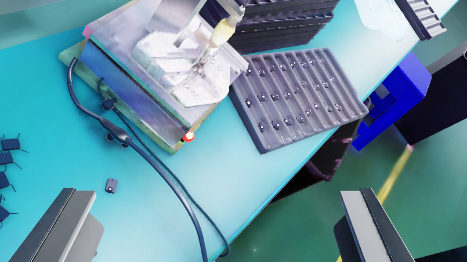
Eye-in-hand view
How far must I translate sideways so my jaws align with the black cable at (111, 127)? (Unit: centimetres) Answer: Left 15.7 centimetres.
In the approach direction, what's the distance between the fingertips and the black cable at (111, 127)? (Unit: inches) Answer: Approximately 12.6 inches.
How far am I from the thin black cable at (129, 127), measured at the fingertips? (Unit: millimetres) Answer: Approximately 421 millimetres.
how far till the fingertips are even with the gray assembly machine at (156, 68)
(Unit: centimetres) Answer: Approximately 35.9 centimetres.
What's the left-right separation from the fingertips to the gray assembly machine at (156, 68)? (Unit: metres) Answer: Left 0.097 metres.
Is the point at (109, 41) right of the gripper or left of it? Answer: Left.
